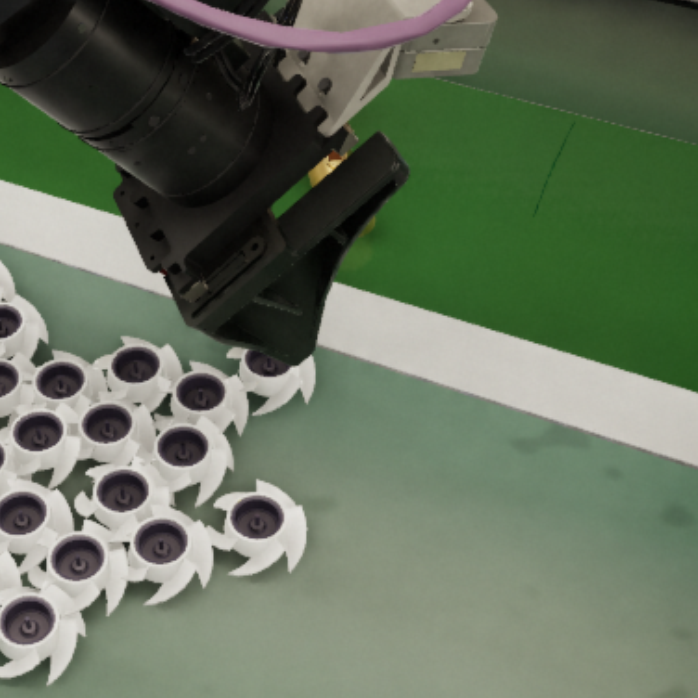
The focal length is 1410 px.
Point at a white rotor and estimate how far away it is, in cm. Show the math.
Position in the image: (21, 626)
Opposite edges: (12, 677), (51, 585)
Apparent size = sqrt((51 - 12)**2 + (677 - 585)**2) = 100 px
Real size ~ 4.0 cm
Distance = focal length * real size / apparent size = 1410 * 4.0 / 100 = 56.4 cm
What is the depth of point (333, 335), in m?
0.673
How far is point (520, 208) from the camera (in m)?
0.734
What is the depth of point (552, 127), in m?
0.776
